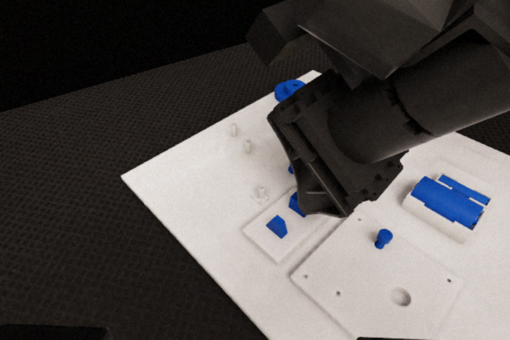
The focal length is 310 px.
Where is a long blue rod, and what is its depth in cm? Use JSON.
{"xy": [461, 188], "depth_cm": 34.0}
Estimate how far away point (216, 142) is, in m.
0.419
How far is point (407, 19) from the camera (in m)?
0.126
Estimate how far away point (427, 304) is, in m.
0.259
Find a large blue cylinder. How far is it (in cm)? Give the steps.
Position in the image: (468, 213)
Opposite edges: (440, 214), (453, 190)
Size in the image = sqrt((453 - 440)^2 + (214 - 190)^2) = 27 px
Physical size ≈ 2.8 cm
Depth = focal length * physical size / size in the image = 310 * 2.8 / 27 = 32.1 cm
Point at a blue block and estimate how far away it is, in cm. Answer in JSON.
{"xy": [279, 224], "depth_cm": 29.5}
